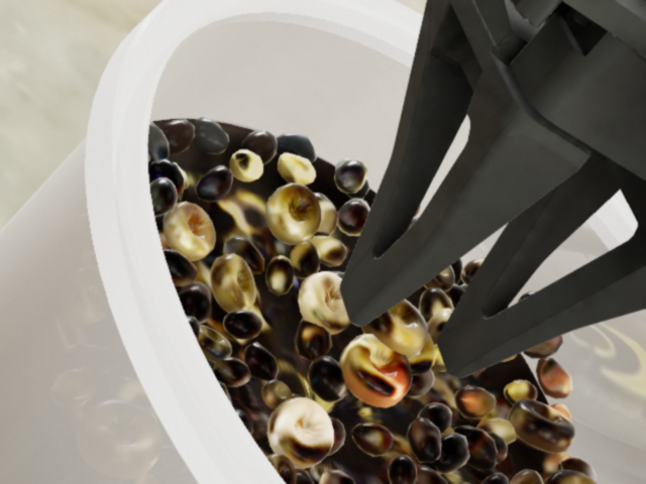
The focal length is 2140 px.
| the olive slice near (370, 357) distance from the spot at (353, 451) | 26 millimeters. |
| depth to the olive slice near (370, 357) | 498 millimeters. |
| the spot at (539, 244) depth from viewpoint | 501 millimeters. |
| the spot at (557, 105) → the spot at (176, 238) length | 110 millimeters. |
| the spot at (557, 105) depth from viewpoint | 427 millimeters. |
| the spot at (353, 451) depth estimate | 509 millimeters. |
| range to the spot at (448, 89) | 480 millimeters. |
